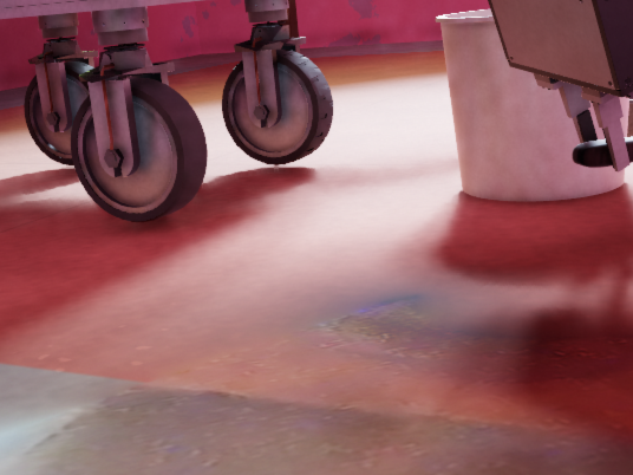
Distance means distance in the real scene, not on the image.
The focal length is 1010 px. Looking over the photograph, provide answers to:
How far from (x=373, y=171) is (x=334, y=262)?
1.365 feet

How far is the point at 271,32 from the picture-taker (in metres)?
1.302

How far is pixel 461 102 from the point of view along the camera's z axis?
1.064m

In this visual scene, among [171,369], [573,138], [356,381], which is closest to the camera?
[356,381]

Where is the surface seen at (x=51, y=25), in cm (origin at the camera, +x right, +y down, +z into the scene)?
(-37.9, -30.3, 144.6)

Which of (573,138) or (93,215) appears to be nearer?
(573,138)

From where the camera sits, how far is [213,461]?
529 mm

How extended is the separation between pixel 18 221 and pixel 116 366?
55.5 cm

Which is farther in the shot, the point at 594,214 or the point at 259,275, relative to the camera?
the point at 594,214

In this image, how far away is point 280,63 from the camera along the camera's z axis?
130.5cm

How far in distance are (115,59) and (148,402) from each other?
51.3 centimetres

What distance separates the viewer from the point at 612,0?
731 mm

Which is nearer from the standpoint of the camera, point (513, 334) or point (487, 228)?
point (513, 334)

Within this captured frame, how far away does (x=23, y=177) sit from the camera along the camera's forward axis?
4.879 ft

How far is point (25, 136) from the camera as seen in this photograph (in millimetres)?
1971

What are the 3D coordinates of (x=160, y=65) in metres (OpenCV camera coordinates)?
(-0.164, -0.180, 1.057)

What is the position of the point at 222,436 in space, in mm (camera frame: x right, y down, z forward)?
(-52, 111, 558)

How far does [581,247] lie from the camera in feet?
2.817

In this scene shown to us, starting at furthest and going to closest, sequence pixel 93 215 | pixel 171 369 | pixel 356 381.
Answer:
pixel 93 215
pixel 171 369
pixel 356 381

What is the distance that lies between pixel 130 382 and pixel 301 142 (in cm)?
71.4

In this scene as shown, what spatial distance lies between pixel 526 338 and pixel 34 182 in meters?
0.956

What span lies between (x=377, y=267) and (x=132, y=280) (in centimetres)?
21.6

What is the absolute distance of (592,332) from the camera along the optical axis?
66.1 cm
